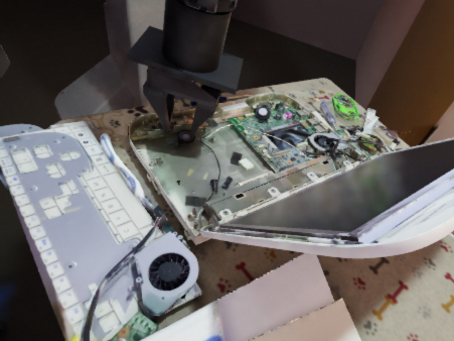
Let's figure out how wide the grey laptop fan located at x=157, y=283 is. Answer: 49 mm
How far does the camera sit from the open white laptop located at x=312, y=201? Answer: 233 mm
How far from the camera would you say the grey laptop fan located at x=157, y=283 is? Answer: 242 mm
